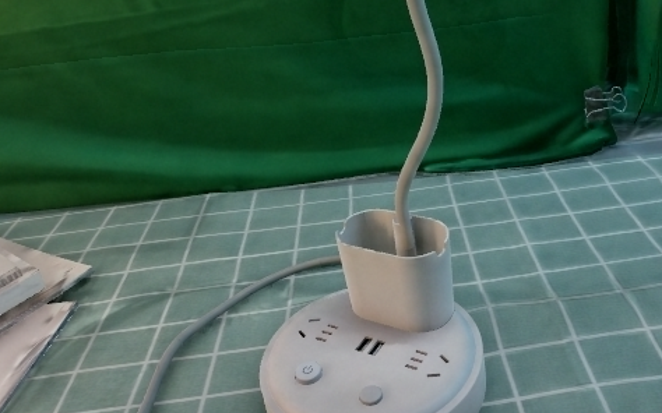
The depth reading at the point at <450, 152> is 0.613 m.
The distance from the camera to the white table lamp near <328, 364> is 0.363 m.
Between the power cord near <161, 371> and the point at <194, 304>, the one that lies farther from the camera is the point at <194, 304>.
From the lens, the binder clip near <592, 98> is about 0.560 m away.
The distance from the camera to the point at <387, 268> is 0.355 m.
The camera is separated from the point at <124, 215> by 0.636 m.
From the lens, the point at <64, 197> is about 0.669 m away.
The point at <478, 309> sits 0.424 m from the camera.
